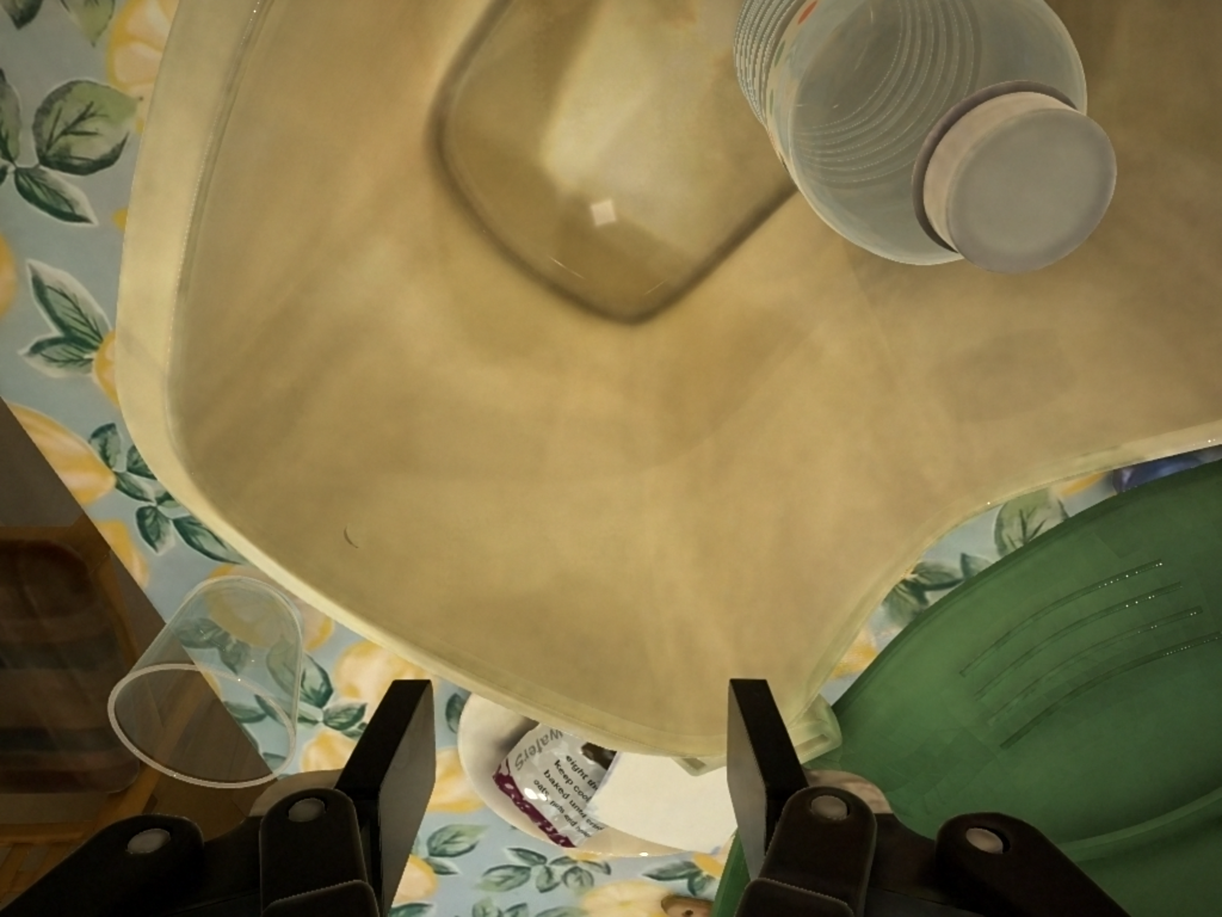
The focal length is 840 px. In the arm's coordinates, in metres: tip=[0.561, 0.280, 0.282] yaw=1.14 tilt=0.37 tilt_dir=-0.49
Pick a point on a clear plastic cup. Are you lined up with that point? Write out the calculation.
Clear plastic cup: at (185, 688)
Where the gripper would land: (612, 255)
Offset right in the image: about -0.254 m
Offset up in the image: about -0.257 m
Image right, in the arm's axes = (cos(yaw), sin(yaw)) = (cos(1.14), sin(1.14)) = (0.418, 0.909)
Image up, in the arm's axes = (-sin(yaw), cos(yaw)) = (-0.909, 0.418)
Move = offset right * image right + offset up * image up = -0.254 * (0.418, 0.909) + (-0.257) * (-0.909, 0.418) = (0.127, -0.338) m
Goal = tip + move = (0.561, 0.280) + (0.127, -0.338) = (0.688, -0.058) m
Distance to move = sqrt(0.127^2 + (-0.338)^2) = 0.361 m
Lined up (within 0.02 m)? 0.361 >= 0.02, so no
